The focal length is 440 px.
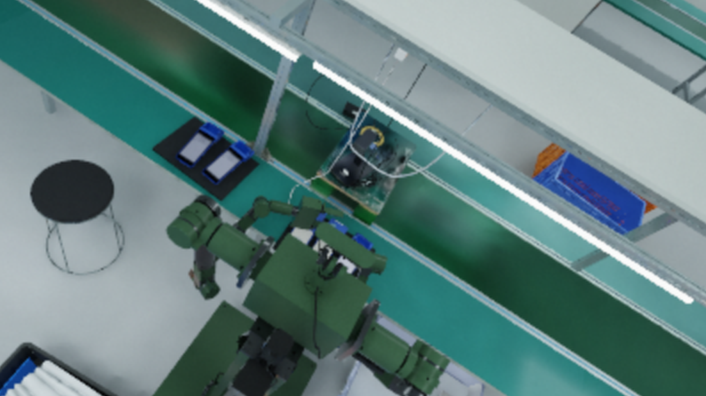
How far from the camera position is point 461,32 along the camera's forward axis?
51.84 inches

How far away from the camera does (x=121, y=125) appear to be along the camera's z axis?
1683 mm

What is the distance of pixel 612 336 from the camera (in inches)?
81.57

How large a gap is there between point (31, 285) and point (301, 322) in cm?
154.5

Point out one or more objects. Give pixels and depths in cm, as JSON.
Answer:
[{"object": "black mat", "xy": [244, 171], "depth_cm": 178.0}, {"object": "round stool", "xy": [79, 187], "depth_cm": 171.7}]

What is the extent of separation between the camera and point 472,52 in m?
1.278

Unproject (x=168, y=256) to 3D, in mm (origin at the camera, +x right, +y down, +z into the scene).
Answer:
(-967, 303, 2210)

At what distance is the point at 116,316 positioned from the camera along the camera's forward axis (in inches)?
77.44

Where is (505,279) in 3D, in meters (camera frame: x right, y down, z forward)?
(0.650, 0.355, 2.016)

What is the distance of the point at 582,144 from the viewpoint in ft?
4.084

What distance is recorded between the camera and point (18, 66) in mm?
1643

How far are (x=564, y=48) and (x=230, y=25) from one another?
1.562 m

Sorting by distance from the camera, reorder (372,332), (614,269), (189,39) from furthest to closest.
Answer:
(614,269) > (189,39) > (372,332)

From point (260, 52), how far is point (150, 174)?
937 millimetres

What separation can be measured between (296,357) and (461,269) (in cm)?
97.1

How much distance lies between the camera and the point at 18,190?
2085 mm

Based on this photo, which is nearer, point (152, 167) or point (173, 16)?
point (173, 16)

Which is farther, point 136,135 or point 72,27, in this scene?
point 72,27
